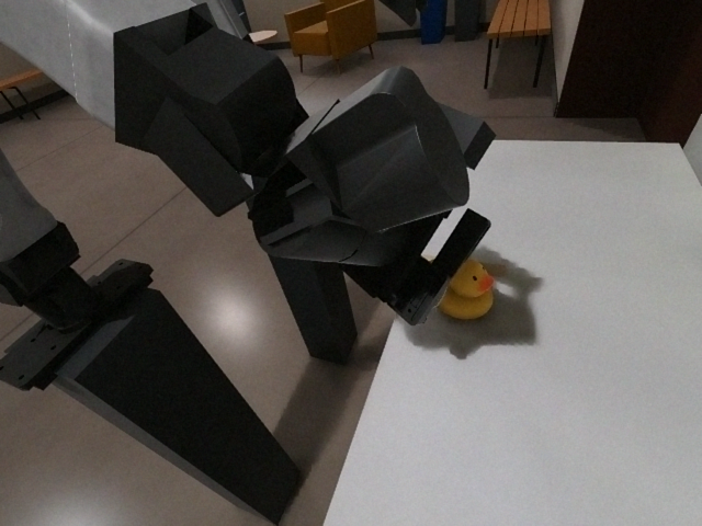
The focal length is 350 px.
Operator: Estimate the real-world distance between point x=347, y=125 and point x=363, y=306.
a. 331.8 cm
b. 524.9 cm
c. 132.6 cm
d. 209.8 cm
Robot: c.
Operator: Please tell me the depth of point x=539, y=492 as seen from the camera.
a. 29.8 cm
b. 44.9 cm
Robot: a.
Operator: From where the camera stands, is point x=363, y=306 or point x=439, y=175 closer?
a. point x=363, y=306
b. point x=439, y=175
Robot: b.
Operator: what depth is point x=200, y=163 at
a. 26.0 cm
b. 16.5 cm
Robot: b.
